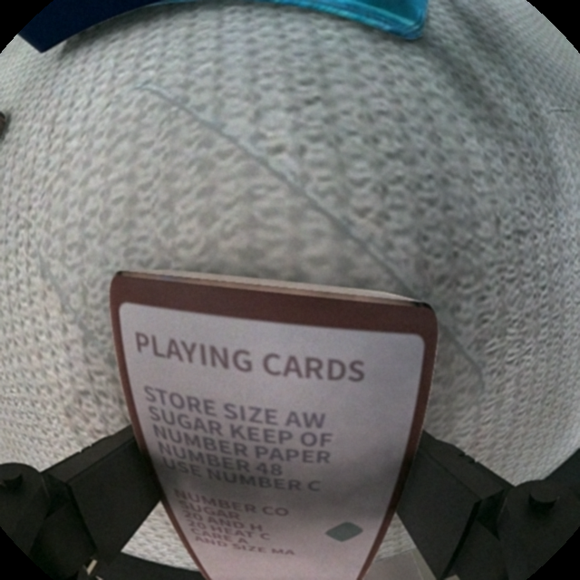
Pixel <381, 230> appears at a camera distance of 6 centimetres.
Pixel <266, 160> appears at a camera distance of 6 centimetres.
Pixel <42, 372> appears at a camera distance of 7 centimetres.
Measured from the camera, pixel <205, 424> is 4 centimetres away.
